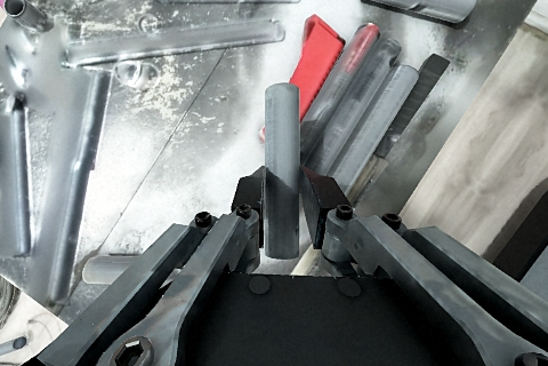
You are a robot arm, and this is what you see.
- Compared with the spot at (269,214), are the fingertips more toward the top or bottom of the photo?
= top
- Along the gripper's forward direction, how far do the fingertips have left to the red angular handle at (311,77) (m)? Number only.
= 0.083
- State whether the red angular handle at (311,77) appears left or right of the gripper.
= right
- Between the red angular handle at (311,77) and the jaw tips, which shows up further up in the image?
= the red angular handle at (311,77)
